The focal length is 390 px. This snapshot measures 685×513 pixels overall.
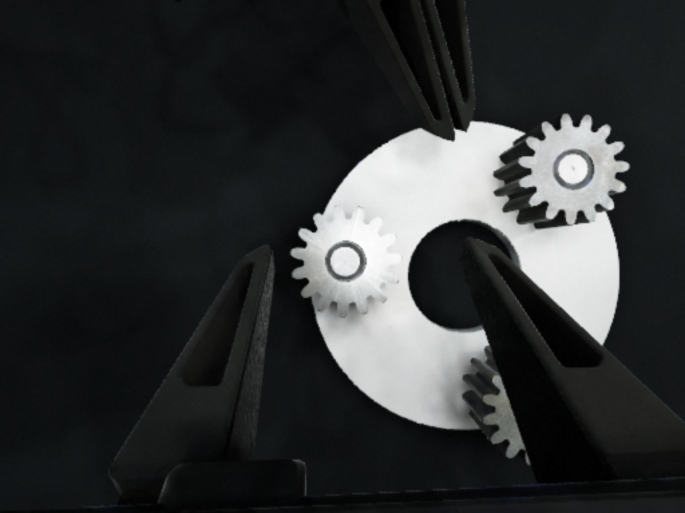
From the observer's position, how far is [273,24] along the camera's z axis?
0.180 m

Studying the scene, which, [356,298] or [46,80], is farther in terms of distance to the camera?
[46,80]

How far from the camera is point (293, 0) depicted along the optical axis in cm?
18.0

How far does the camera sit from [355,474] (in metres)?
0.182

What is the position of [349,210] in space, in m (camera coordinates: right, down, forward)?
(0.003, -0.020, 0.173)

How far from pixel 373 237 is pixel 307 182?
5.2 centimetres

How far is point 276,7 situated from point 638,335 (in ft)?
0.740

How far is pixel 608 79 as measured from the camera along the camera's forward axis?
0.180 m

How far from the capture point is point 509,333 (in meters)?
0.089

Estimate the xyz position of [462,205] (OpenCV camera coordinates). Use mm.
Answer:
(53, -23, 173)

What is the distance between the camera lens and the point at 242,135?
18.0 cm

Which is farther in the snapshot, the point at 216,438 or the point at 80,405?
the point at 80,405

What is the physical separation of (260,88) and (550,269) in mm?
154

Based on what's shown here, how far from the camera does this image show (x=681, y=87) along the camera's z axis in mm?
180

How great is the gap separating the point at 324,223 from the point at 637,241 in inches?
5.79

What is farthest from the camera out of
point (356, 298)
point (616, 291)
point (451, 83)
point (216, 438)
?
point (616, 291)

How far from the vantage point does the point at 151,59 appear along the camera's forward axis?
180mm
